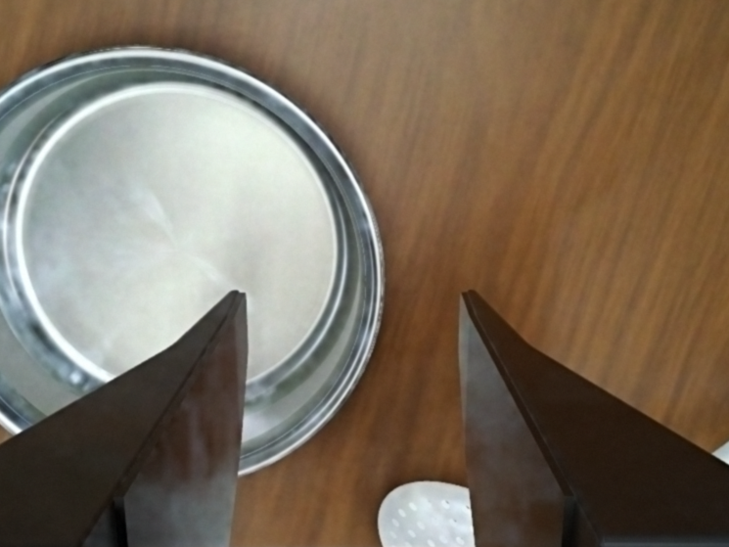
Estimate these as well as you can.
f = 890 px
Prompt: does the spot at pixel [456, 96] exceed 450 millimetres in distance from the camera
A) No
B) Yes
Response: A

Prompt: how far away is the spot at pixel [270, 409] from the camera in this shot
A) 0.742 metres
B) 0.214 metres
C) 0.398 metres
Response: B

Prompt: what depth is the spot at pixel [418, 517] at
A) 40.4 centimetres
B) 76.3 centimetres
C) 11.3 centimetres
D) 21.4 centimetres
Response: D

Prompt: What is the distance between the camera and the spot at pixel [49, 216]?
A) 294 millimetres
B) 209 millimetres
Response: B

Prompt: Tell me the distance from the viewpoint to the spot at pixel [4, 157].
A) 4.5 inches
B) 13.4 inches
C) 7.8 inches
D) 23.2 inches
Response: C

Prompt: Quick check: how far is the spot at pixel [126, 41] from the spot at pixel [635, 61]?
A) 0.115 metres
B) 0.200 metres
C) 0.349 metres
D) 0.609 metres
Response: A

